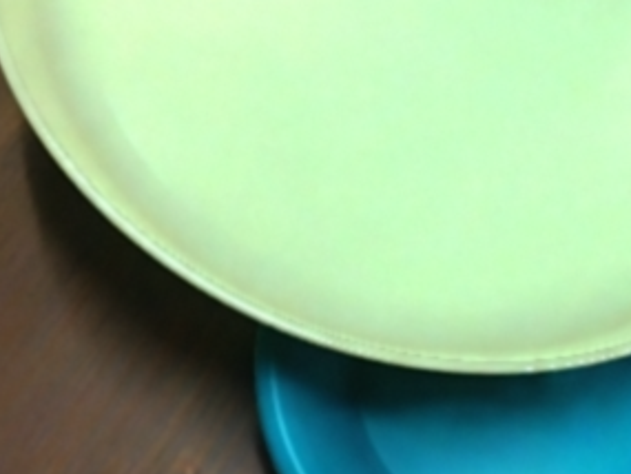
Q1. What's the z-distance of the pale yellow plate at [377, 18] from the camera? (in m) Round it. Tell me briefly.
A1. Somewhere near 0.22 meters.

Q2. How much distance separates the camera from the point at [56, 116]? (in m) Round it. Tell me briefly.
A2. Depth: 0.20 meters.

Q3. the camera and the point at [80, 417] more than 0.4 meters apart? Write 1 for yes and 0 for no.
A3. 0

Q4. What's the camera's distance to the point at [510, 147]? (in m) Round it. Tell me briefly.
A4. Close to 0.22 meters.

